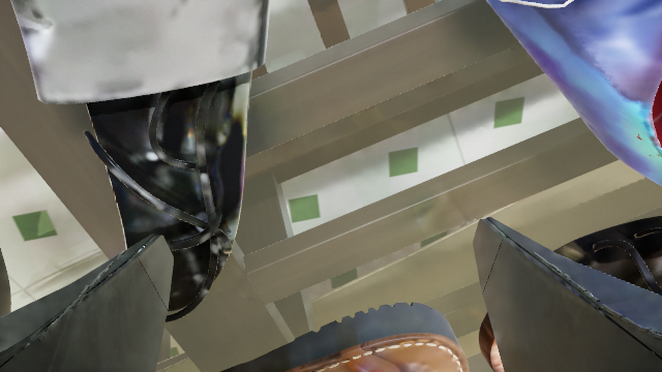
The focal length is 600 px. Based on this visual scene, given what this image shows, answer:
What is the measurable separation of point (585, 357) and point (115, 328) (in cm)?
8.4

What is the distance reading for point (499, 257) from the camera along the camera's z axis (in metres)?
0.131

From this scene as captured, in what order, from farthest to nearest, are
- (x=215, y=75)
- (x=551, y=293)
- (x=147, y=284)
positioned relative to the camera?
1. (x=215, y=75)
2. (x=147, y=284)
3. (x=551, y=293)

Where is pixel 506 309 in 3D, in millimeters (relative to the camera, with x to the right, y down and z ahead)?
(38, 27, 129)

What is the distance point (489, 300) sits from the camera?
14.0 centimetres

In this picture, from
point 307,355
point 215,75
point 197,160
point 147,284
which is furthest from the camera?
point 307,355

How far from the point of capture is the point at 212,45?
0.609 ft

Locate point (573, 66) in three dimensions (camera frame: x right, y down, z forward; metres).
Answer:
(0.080, -0.039, 0.197)

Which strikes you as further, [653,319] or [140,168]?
[140,168]

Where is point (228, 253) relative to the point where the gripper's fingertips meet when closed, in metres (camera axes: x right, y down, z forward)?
(-0.037, 0.018, 0.088)

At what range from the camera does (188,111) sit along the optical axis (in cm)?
20.8

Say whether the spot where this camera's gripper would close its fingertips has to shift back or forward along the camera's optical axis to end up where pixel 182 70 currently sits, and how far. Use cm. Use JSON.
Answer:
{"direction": "forward", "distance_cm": 4.3}

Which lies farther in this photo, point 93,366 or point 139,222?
point 139,222

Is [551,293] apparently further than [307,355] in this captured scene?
No

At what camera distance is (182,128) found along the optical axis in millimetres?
210

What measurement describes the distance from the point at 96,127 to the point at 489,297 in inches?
5.53

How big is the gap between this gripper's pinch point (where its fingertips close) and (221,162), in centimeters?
8.3

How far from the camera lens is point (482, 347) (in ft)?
0.938

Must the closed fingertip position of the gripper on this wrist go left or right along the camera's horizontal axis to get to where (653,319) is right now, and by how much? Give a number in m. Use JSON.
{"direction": "right", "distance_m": 0.046}

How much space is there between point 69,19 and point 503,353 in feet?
0.478

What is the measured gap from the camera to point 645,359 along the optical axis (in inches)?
2.94

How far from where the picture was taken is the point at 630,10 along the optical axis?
0.173 meters

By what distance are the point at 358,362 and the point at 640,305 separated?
0.221 m

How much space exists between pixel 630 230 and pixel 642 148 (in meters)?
0.071

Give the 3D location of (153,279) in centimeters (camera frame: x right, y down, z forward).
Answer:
(-4.1, 2.1, 13.7)

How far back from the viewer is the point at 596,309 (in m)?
0.087

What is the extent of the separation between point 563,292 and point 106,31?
0.468 feet
